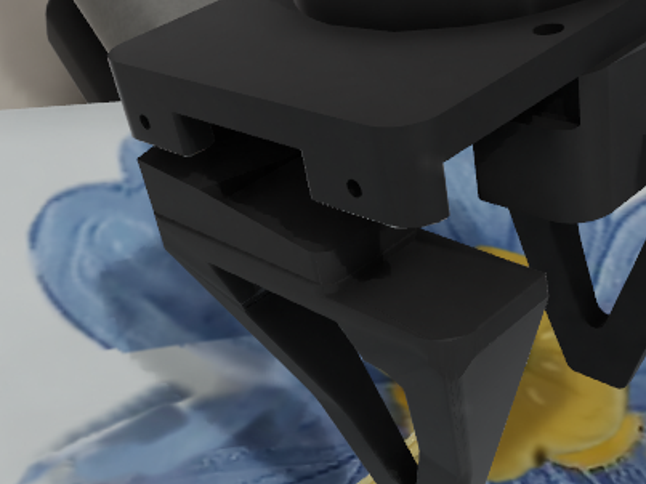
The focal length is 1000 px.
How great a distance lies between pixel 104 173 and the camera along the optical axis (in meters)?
0.315

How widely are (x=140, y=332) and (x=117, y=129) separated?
0.082 meters

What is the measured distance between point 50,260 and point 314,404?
8.9cm

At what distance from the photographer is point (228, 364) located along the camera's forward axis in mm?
276

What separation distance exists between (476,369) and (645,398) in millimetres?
184

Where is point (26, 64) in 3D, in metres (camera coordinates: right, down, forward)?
(-0.287, -0.170, 0.968)

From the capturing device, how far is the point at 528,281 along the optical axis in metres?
0.131

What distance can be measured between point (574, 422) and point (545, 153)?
17.0 centimetres

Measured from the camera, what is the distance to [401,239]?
5.65 inches

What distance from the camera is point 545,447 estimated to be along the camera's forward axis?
27.9 cm

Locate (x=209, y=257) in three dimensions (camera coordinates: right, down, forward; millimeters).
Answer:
(-18, 2, 157)

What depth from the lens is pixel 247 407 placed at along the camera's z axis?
268mm

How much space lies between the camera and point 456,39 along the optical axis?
13.0 cm

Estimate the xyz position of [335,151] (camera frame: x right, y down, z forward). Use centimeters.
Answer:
(0.1, -1.1, 11.9)

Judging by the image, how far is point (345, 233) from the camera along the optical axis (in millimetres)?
138

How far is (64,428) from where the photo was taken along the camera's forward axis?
10.14 inches
